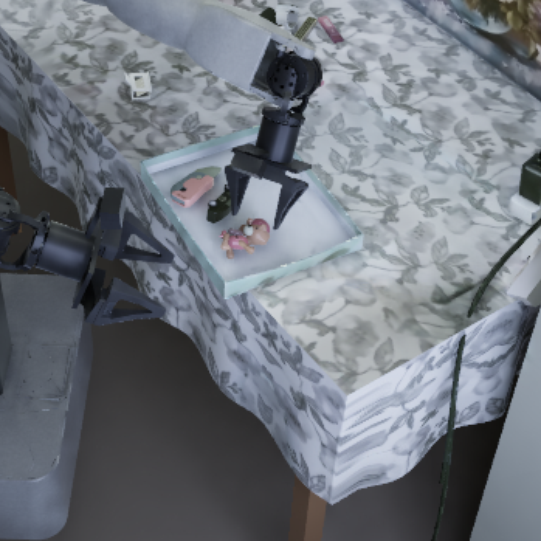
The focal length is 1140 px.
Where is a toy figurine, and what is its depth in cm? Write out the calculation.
Location: (258, 234)
Edge pixels: (222, 249), (269, 227)
Size in the image = sqrt((269 - 222)^2 + (249 - 227)^2) = 52 px
Physical size: about 7.8 cm
Distance from the camera = focal length * physical size / size in the image = 1140 * 7.8 / 52 = 171.0 cm
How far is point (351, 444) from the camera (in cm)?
160.1
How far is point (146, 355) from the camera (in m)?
2.506
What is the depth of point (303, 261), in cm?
165.1
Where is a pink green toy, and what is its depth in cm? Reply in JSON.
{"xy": [196, 185], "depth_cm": 177.0}
